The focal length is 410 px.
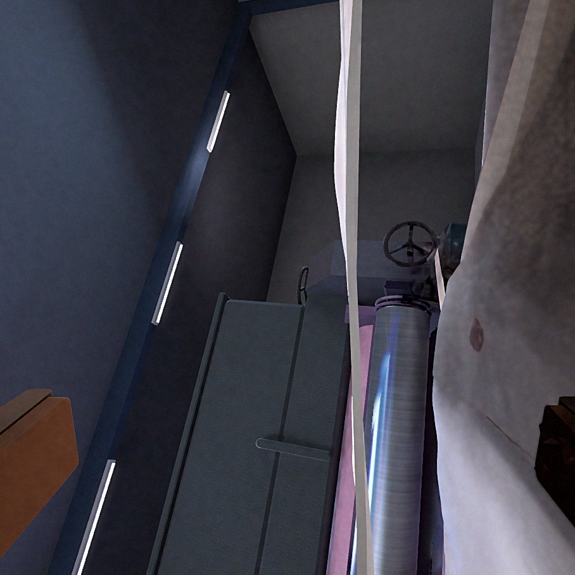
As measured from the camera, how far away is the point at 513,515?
286 mm

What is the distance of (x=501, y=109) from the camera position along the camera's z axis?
0.398 meters

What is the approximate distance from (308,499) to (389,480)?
38.1cm

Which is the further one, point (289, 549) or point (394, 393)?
point (289, 549)

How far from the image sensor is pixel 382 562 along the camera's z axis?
121.1 centimetres

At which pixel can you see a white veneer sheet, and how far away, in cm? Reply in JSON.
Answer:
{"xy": [346, 189], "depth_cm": 3.9}

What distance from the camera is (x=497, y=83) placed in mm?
452

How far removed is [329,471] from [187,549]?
2.056 ft

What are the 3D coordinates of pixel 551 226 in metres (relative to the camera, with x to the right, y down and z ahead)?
(0.116, -0.027, 0.179)

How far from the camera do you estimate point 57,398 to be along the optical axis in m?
0.063

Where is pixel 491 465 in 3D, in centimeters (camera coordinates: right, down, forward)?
(17.5, 15.3, 35.5)

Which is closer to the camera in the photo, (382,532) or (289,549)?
(382,532)

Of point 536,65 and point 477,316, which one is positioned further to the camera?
point 477,316

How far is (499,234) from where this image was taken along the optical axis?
29.2 centimetres

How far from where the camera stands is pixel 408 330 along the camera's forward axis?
1.439 m

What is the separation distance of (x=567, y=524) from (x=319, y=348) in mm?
1556

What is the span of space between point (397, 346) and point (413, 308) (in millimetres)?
152

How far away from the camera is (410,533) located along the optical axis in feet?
4.089
